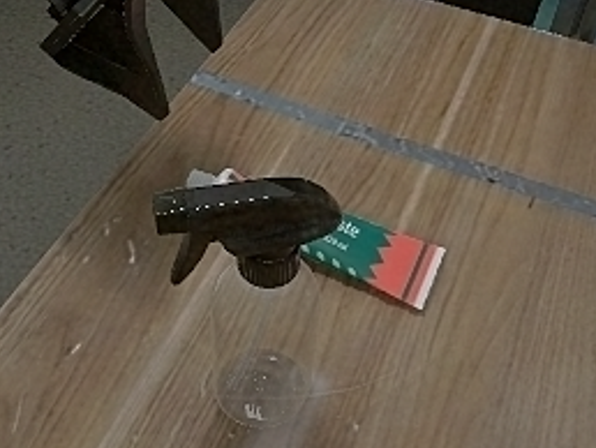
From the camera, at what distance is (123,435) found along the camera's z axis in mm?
492

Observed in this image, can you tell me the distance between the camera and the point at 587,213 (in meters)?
0.632

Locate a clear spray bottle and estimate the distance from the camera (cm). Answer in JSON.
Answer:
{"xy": [262, 331], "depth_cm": 42.3}

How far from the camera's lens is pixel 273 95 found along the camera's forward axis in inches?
27.58

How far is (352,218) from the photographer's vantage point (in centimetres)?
59.0

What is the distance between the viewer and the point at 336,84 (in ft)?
2.349

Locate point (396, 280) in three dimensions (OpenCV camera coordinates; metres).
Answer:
(0.067, 0.037, 0.566)

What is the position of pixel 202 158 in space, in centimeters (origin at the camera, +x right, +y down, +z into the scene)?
(-7.6, -5.3, 64.6)

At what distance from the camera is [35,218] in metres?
1.728

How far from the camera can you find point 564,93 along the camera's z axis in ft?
2.385

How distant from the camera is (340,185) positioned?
25.01 inches
